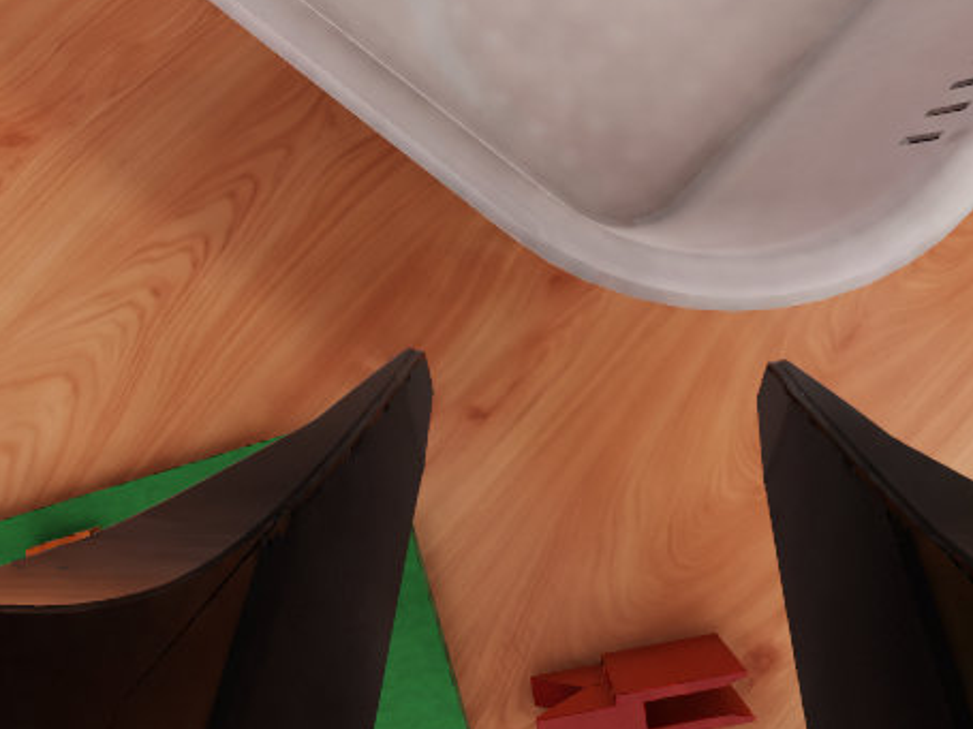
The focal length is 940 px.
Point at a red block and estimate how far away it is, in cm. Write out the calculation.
Pixel: (683, 702)
Opposite edges: (543, 713), (748, 675)
Apparent span = sqrt((748 - 543)^2 + (713 - 675)^2) = 208 px
True span: about 6.9 cm
Depth = focal length * true span / apparent span = 940 * 6.9 / 208 = 31.2 cm
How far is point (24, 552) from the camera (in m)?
0.331
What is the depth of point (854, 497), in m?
0.098
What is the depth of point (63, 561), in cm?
7.0
